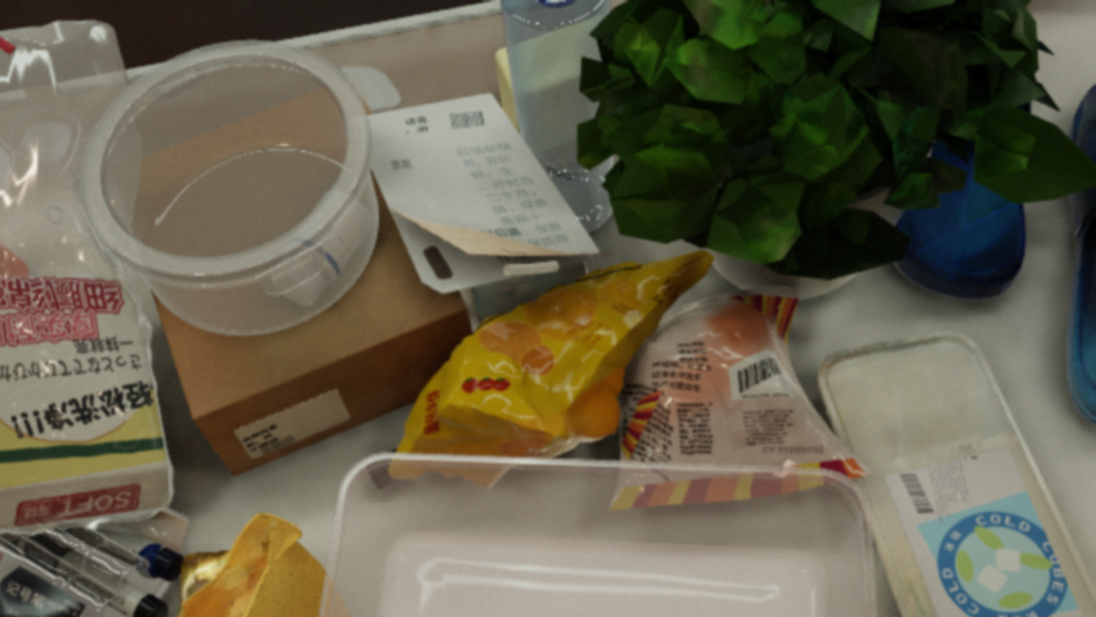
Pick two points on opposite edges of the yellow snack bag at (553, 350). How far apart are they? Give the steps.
Physical span ≈ 8.9 cm
Endpoints: (534, 301), (589, 441)
Span in pixels = √((589 - 534)² + (441 - 301)²) = 150 px
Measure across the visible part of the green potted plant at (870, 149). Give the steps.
Physical span ≈ 23.9 cm
Endpoints: (576, 149), (1081, 149)
Span in pixels = 1081 - 576 = 505 px
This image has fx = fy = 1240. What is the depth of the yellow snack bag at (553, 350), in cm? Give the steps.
Depth = focal length · physical span / span in pixels = 1240 · 8.9 / 150 = 73.6 cm
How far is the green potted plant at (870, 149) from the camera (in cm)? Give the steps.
Depth = focal length · physical span / span in pixels = 1240 · 23.9 / 505 = 58.7 cm
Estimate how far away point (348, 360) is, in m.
0.720
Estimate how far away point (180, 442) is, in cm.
79.9
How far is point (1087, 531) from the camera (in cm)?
70.2
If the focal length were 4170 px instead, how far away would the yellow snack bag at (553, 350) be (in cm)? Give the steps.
Depth = focal length · physical span / span in pixels = 4170 · 8.9 / 150 = 247.4 cm
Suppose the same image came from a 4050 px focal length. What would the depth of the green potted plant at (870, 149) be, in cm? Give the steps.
Depth = focal length · physical span / span in pixels = 4050 · 23.9 / 505 = 191.7 cm
